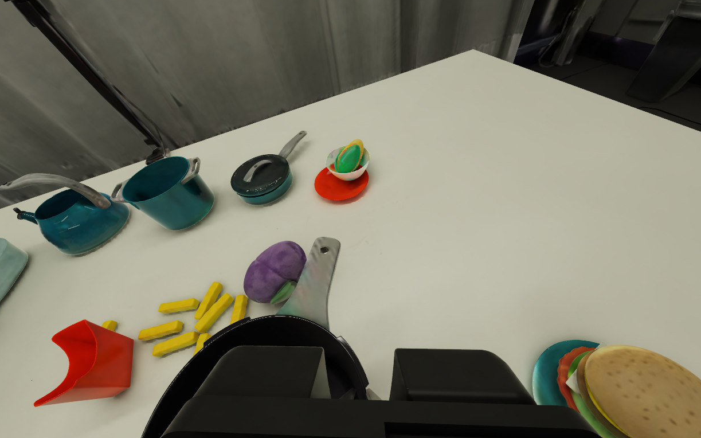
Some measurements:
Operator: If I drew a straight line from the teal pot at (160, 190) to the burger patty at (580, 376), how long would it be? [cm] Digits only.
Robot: 63.2
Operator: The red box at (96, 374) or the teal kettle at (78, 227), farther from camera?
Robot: teal kettle
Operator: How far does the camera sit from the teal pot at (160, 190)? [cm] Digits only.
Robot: 44.5
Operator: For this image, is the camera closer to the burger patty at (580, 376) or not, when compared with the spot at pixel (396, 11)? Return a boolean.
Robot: true
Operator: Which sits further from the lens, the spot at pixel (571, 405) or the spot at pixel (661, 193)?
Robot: spot at pixel (661, 193)
